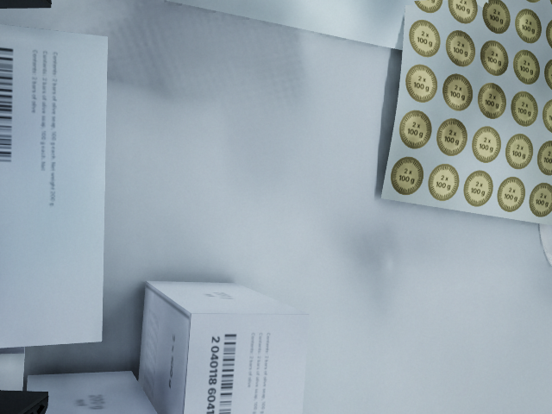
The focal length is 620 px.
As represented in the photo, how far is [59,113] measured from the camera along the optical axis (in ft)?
0.657

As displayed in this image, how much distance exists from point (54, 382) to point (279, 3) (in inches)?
8.35

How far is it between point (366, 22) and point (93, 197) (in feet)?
0.652

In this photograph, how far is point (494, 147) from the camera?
0.368 m

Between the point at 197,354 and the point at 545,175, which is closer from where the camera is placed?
the point at 197,354

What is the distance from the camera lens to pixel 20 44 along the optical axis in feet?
0.641

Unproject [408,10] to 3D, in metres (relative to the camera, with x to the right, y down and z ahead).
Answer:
(0.074, -0.110, 0.348)

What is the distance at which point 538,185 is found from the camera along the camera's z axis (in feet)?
1.257

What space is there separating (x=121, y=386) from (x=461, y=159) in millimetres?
224

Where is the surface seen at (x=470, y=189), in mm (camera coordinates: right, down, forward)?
(115, -10, 365)

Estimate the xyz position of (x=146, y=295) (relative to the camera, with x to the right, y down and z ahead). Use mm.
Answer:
(-62, 42, 295)

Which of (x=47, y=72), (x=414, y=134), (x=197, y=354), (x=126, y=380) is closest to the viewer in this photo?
(x=47, y=72)

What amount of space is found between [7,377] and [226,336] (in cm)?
7.3

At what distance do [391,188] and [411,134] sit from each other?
32mm

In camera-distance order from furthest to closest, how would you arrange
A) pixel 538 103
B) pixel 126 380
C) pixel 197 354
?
1. pixel 538 103
2. pixel 126 380
3. pixel 197 354

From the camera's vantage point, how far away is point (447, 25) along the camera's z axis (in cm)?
35.7

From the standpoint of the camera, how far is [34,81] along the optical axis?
0.647 feet

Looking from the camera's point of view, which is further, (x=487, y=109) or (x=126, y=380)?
(x=487, y=109)

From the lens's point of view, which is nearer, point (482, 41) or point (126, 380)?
point (126, 380)

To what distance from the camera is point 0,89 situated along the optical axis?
0.635ft

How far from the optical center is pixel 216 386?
222 mm

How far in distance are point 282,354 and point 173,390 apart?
0.043m

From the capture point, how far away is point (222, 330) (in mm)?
223
